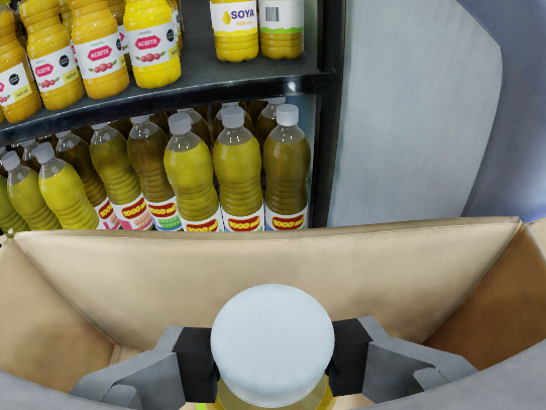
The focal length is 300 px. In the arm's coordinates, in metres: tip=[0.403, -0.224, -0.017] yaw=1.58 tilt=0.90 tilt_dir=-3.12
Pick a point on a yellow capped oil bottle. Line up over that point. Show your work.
Yellow capped oil bottle: pixel (85, 2)
Spot straight below the gripper: (271, 368)
Offset right in the picture: about -0.191 m
Offset up in the picture: about 0.304 m
Picture right, in the arm's axes = (cos(yaw), sin(yaw)) = (cos(1.58), sin(1.58)) = (-0.009, 1.000)
Picture up, in the arm's axes = (-sin(yaw), cos(yaw)) = (-1.000, -0.009)
Move = offset right * picture right + offset up * picture up = -0.191 * (-0.009, 1.000) + 0.304 * (-1.000, -0.009) = (-0.302, -0.194) m
New position = tip + move = (0.403, -0.224) + (-0.302, -0.194) = (0.101, -0.418) m
Length of the move = sqrt((-0.302)^2 + (-0.194)^2) = 0.359 m
Already lined up (within 0.02 m)? 0.359 >= 0.02, so no
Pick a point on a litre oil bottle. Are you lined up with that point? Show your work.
Litre oil bottle: pixel (291, 208)
Spot straight below the gripper: (271, 368)
Offset right in the picture: about 0.048 m
Offset up in the picture: about 0.331 m
Picture right, in the arm's axes = (cos(yaw), sin(yaw)) = (cos(1.58), sin(1.58)) = (-0.009, 1.000)
Picture up, in the arm's axes = (-sin(yaw), cos(yaw)) = (-1.000, -0.009)
Move = offset right * picture right + offset up * picture up = 0.048 * (-0.009, 1.000) + 0.331 * (-1.000, -0.009) = (-0.331, 0.045) m
New position = tip + move = (0.403, -0.224) + (-0.331, 0.045) = (0.072, -0.179) m
Length of the move = sqrt((-0.331)^2 + 0.045^2) = 0.334 m
Lined up (within 0.02 m)? 0.334 >= 0.02, so no
